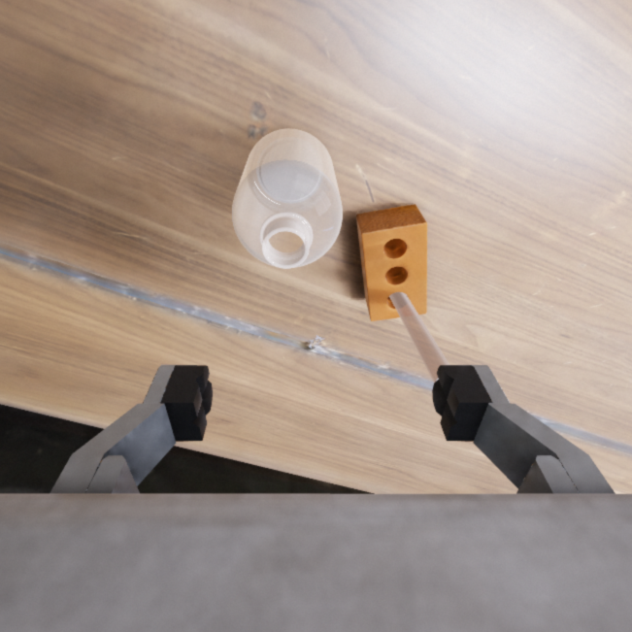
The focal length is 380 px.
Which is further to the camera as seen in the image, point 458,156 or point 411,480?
point 411,480

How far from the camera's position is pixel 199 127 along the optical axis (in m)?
0.287

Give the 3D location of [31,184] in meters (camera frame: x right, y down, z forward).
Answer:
(-0.247, -0.116, 0.311)

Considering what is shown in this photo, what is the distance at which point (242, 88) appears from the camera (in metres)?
0.271

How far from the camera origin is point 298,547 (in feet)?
0.236

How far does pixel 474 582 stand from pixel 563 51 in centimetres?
34.4

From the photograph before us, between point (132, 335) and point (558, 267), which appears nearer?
point (558, 267)

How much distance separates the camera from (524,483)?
0.333ft

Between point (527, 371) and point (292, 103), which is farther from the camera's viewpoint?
point (527, 371)

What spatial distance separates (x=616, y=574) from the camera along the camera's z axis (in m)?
0.071

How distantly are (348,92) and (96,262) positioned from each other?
0.282 m

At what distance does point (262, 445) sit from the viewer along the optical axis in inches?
22.61

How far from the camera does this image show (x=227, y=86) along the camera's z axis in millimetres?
270

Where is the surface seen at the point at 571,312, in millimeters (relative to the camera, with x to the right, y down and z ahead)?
(279, -9, 428)

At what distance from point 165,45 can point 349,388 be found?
40.5cm

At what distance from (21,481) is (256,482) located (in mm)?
307

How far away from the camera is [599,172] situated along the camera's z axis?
32.6cm
